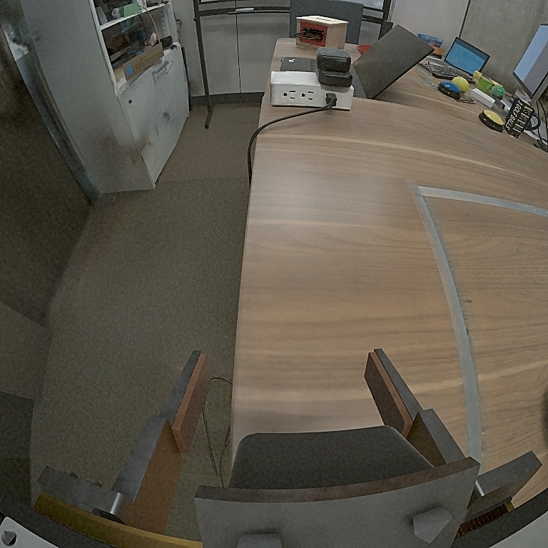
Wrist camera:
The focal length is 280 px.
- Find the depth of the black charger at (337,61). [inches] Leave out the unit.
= 13.3
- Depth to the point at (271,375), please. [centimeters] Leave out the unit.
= 21.4
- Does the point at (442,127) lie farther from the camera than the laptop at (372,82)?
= no
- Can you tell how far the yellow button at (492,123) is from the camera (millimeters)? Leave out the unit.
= 543
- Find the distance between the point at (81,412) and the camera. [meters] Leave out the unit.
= 0.913
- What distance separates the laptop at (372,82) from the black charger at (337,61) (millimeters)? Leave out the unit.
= 289
